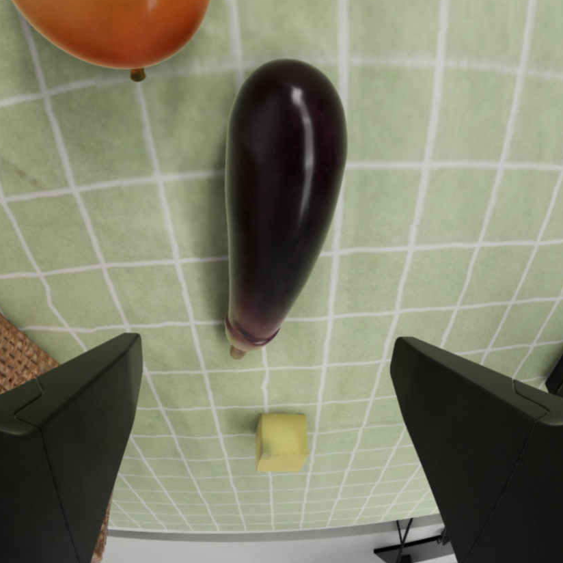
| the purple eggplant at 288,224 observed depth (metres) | 0.147 |
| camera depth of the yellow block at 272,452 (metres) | 0.298 |
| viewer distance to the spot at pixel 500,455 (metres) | 0.066 |
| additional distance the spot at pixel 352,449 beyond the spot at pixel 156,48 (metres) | 0.276 |
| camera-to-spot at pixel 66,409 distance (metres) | 0.058 |
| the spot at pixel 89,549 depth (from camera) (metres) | 0.065 |
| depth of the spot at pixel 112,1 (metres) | 0.085 |
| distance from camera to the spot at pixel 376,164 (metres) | 0.184 |
